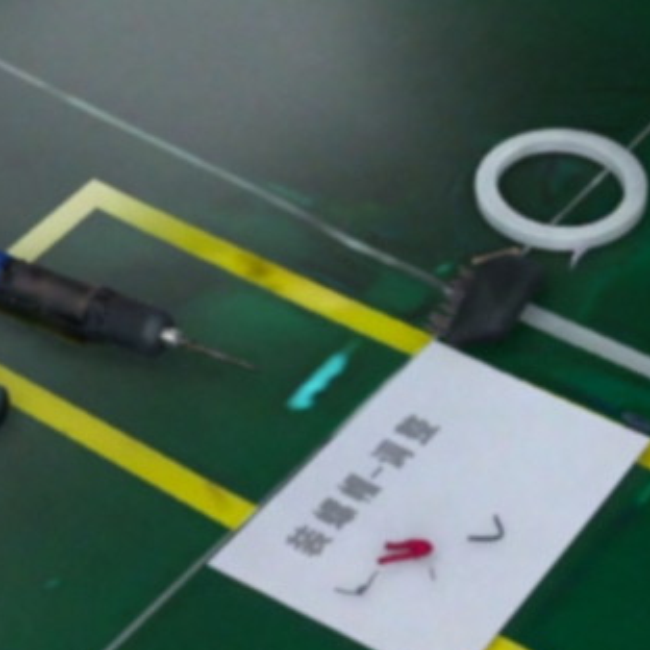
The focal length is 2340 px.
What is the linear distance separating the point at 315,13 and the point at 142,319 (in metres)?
0.36

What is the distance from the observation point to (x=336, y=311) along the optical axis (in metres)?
1.41

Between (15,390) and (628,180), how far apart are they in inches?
15.87

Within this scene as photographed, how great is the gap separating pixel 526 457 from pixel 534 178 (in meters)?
0.24

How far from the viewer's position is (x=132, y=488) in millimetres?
1317

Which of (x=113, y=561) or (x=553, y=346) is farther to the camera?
(x=553, y=346)

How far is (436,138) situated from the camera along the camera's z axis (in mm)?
1525

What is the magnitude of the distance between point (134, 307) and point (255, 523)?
0.16 metres

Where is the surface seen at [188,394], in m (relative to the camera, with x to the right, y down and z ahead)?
(-0.080, 0.041, 1.368)

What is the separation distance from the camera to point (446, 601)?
124.2cm

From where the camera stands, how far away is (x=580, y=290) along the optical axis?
1413 mm

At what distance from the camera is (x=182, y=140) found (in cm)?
153.8

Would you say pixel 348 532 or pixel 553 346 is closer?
pixel 348 532

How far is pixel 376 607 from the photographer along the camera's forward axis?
1.24 metres

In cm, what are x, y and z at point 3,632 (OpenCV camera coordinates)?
(-17.2, 16.4, 124.7)

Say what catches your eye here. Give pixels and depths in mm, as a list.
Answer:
- white tape roll [628, 178]: 1469 mm
- white paper sheet [434, 419]: 1339 mm

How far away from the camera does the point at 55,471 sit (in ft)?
4.36
